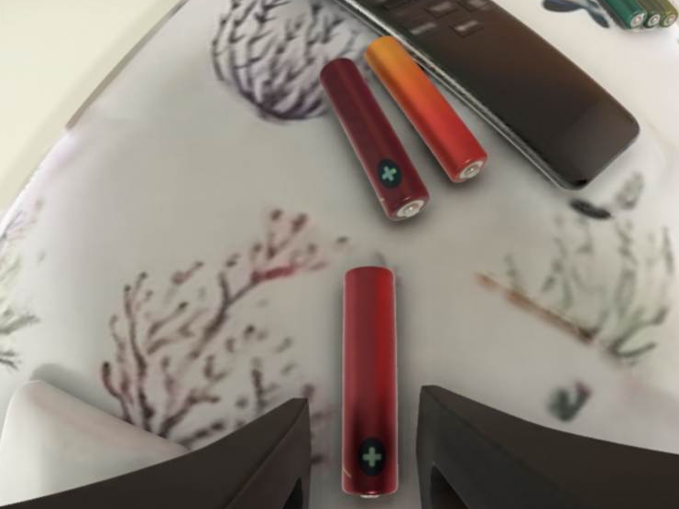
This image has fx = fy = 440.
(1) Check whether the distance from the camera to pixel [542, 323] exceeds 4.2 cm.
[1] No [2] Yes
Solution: 2
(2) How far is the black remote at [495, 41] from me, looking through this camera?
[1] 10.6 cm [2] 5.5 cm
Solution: 1
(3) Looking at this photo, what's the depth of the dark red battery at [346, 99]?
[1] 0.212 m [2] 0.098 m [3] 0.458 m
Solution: 2
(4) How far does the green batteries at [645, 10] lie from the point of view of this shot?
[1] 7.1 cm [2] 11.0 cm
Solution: 2
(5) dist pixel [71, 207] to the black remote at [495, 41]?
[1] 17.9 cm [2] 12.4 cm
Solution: 2
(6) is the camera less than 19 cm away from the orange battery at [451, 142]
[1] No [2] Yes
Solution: 2
